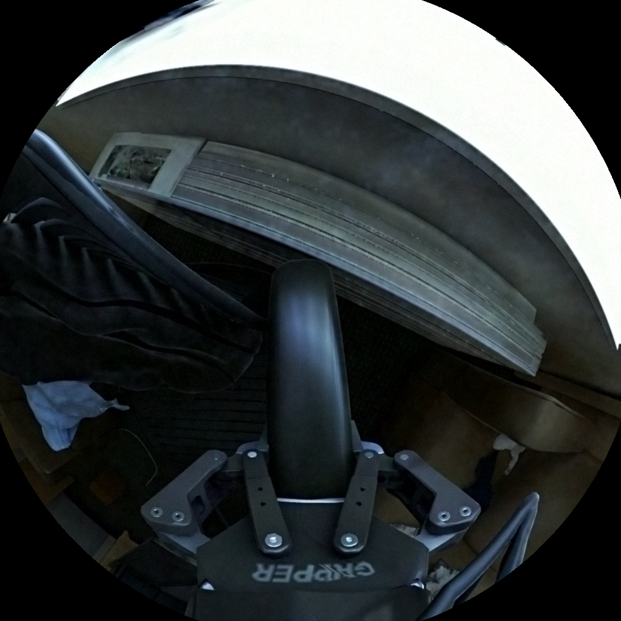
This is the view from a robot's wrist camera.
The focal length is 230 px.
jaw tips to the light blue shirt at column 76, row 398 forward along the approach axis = 6.5 centimetres
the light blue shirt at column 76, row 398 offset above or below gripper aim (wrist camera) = down: 6.7 centimetres
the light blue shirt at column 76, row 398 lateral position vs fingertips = left: 40.2 centimetres
